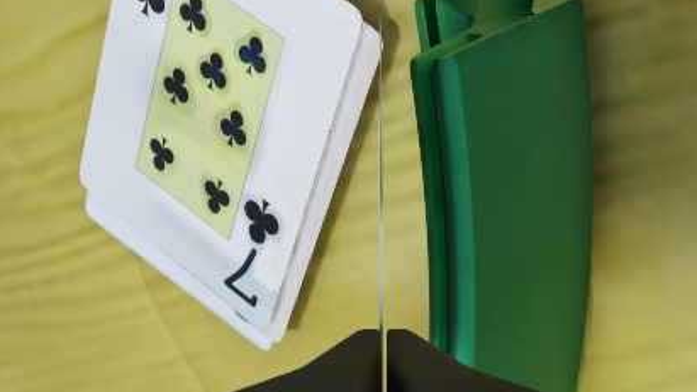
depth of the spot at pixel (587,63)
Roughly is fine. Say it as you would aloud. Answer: Twenty-seven centimetres.
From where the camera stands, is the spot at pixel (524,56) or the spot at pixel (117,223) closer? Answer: The spot at pixel (524,56).
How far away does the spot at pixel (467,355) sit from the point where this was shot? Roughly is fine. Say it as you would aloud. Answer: Twenty-six centimetres.
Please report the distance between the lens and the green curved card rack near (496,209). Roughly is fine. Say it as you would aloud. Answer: Twenty-five centimetres.
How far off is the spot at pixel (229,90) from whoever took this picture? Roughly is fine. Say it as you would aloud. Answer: Thirty-two centimetres.
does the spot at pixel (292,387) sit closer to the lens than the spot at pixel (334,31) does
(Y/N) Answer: Y.
